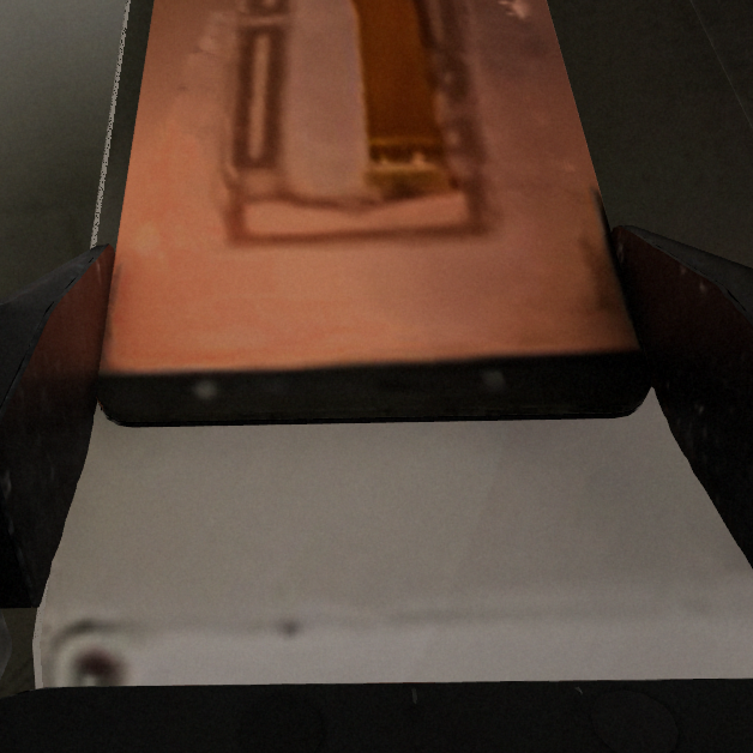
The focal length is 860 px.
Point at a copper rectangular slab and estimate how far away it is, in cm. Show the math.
Pixel: (368, 203)
Edge pixels: (121, 214), (604, 205)
Size in the image = sqrt((604 - 121)^2 + (214 - 205)^2) = 483 px
Actual size: about 7.3 cm
Distance = focal length * actual size / size in the image = 860 * 7.3 / 483 = 13.0 cm
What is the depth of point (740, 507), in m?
0.090
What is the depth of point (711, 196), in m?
0.151
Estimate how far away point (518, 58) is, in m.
0.149
